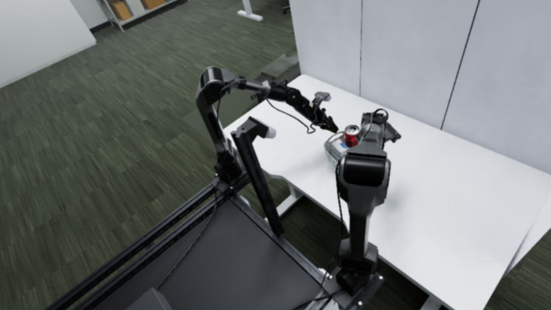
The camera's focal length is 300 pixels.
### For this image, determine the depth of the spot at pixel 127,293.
The camera is 1.00 m from the spot at pixel 127,293.

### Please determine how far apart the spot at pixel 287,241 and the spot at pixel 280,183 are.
I'd say 1.12 m.

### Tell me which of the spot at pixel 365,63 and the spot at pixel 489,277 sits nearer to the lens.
The spot at pixel 489,277, I think.

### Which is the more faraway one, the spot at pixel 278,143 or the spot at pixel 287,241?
The spot at pixel 278,143 is further away.

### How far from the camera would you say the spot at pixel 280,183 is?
2.12 m, roughly.

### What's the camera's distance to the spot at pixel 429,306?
Approximately 1.39 m.

